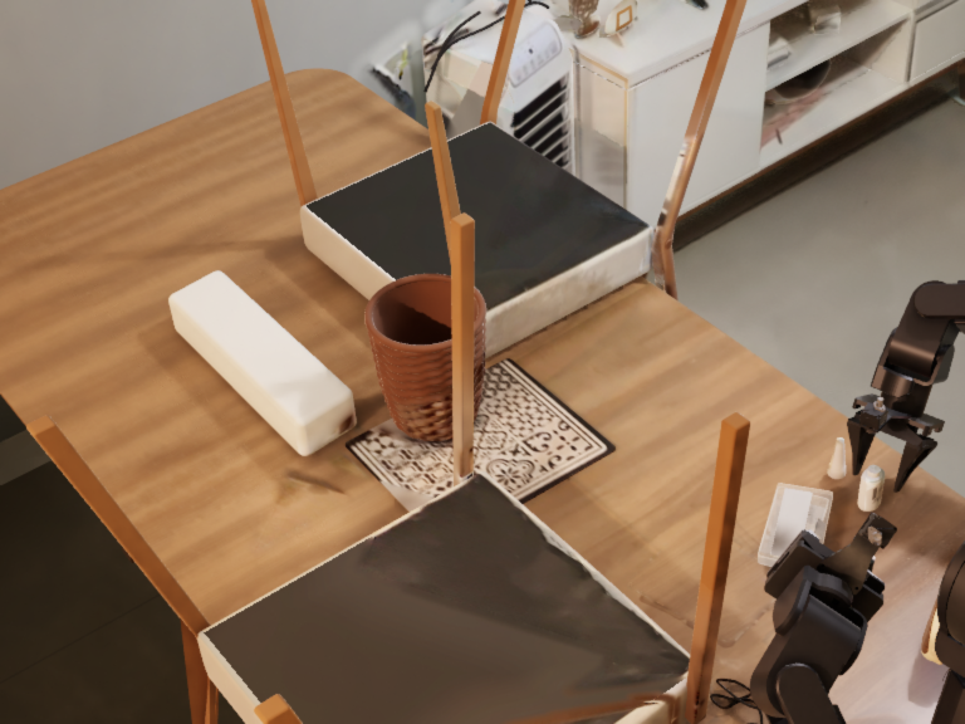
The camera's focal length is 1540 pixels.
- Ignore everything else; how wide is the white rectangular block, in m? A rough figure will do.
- 0.1 m
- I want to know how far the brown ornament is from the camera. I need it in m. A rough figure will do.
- 3.3 m
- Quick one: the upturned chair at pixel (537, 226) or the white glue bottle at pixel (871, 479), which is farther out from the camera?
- The upturned chair
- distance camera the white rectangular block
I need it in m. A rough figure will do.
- 2.1 m
